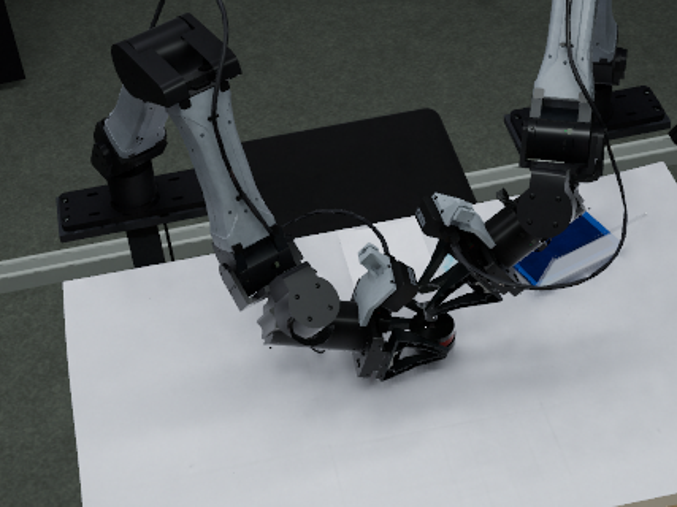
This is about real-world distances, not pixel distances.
How long would a straight line from the spot at pixel 389,132 to the spot at pixel 571,32 be?
Answer: roughly 0.75 m
Guess how far the spot at pixel 666,124 is from the lens.
Answer: roughly 1.88 m
If you measured from the camera, would the spot at pixel 267,271 or the spot at pixel 389,132 be closer?
Answer: the spot at pixel 267,271
